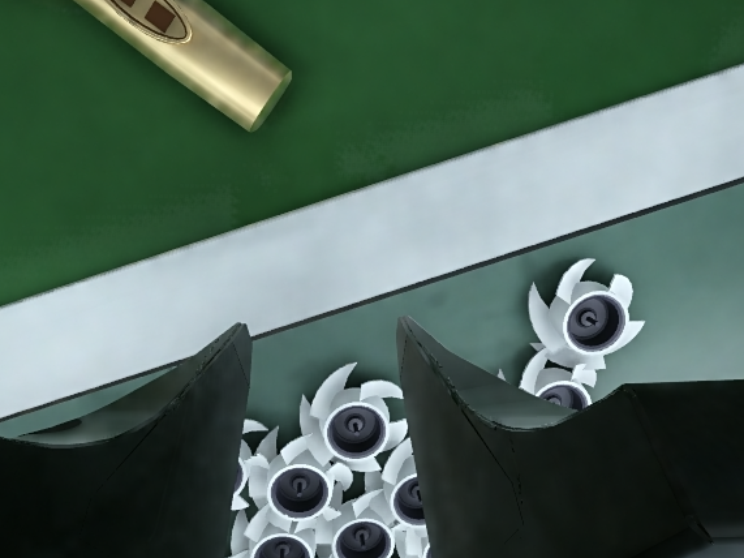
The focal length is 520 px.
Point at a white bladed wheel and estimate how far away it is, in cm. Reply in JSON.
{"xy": [362, 415], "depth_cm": 20.2}
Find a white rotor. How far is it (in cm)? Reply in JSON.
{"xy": [304, 485], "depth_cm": 20.5}
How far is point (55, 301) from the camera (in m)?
0.19
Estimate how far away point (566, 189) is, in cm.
19.6
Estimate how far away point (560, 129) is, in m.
0.19
